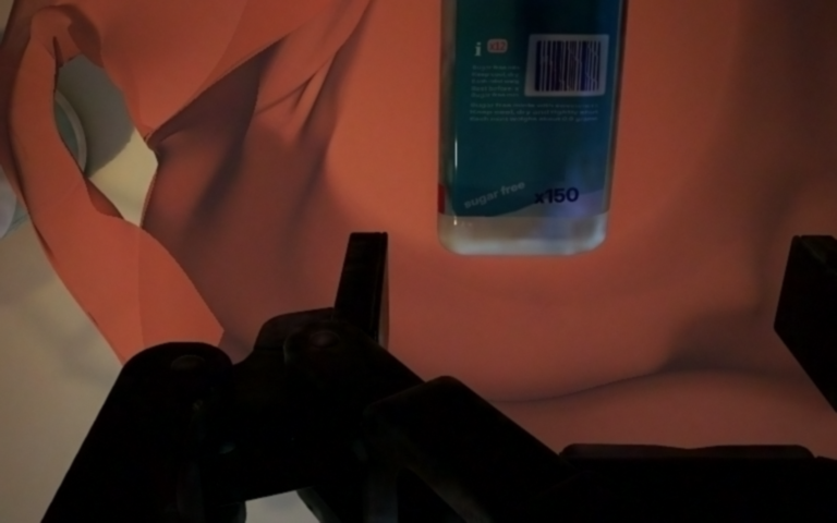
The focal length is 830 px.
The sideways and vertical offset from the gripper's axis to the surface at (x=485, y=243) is 9 mm to the left and 42 mm down.
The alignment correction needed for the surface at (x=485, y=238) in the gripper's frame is 9 mm to the left and 40 mm down.
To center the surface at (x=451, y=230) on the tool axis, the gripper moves 21 mm to the left and 38 mm down.
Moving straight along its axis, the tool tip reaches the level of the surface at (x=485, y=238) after 100 mm.
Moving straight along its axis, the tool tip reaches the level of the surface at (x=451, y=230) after 101 mm.
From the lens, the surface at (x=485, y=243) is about 279 mm away.
